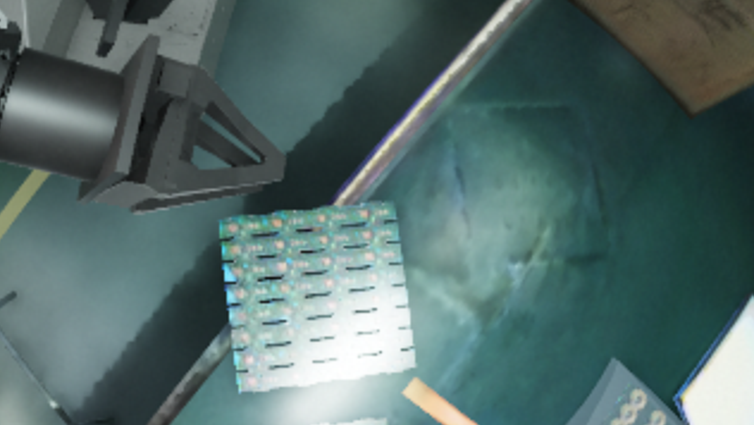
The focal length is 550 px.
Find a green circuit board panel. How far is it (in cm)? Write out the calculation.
Pixel: (258, 376)
Opposite edges: (306, 210), (327, 379)
Apparent size = √((327 − 306)² + (379 − 210)²) = 170 px
Real size ≈ 13.0 cm
Distance = focal length × real size / apparent size = 550 × 13.0 / 170 = 42.1 cm
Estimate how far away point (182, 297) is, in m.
1.146
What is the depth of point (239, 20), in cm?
122.2
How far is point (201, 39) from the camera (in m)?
0.963
